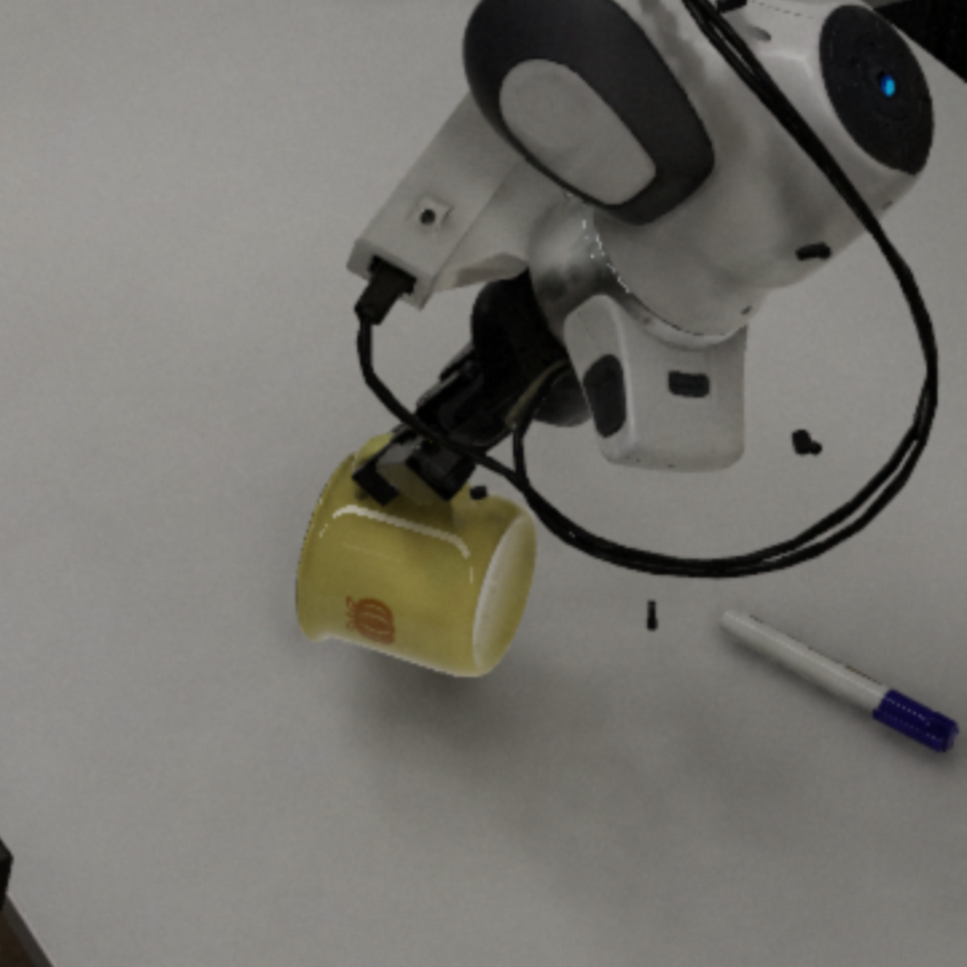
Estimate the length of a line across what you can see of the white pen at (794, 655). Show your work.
True span ~ 9.2 cm
Opposite edges: (722, 617), (880, 700)
Span in the image = sqrt((880 - 722)**2 + (700 - 617)**2) = 178 px
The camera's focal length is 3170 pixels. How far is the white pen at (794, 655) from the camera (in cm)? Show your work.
Distance = focal length * true span / span in the image = 3170 * 9.2 / 178 = 163.8 cm
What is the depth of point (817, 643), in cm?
158.8
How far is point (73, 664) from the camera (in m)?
1.58
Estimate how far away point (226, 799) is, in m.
1.51
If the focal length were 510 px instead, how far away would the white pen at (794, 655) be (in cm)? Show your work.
Distance = focal length * true span / span in the image = 510 * 9.2 / 178 = 26.4 cm
